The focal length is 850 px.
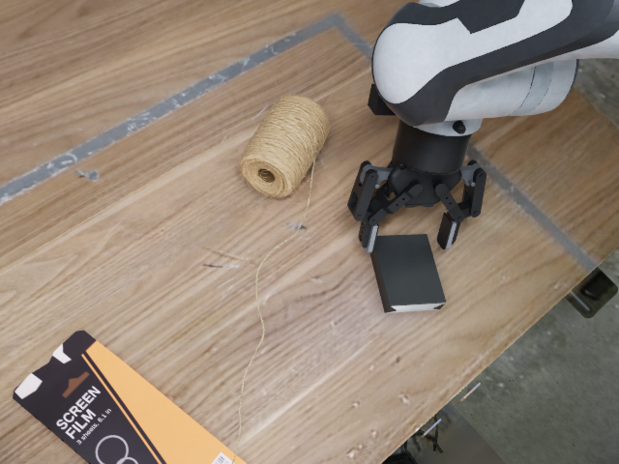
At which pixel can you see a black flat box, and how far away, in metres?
[403, 265], 0.941 metres

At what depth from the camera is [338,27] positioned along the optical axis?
1137 mm

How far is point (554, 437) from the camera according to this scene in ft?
5.38

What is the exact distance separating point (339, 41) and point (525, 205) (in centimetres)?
32.5

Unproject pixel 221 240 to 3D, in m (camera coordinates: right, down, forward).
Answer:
(-0.096, 0.009, 0.922)

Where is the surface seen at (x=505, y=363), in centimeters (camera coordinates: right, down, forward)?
(37.9, 25.5, 164.0)

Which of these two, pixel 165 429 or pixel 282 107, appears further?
pixel 282 107

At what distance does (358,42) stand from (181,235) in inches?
15.53

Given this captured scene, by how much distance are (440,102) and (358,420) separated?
35.0 cm

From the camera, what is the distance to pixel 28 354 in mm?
805

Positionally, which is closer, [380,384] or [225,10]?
[380,384]

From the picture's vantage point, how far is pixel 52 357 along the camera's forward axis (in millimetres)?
807

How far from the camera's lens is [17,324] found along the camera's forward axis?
2.682 feet

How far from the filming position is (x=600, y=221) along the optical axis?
1074mm

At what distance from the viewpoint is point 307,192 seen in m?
0.98

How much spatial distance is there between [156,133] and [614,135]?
24.58 inches

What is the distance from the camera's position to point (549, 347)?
1519 mm

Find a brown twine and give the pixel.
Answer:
(284,146)

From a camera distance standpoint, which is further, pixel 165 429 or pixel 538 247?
pixel 538 247
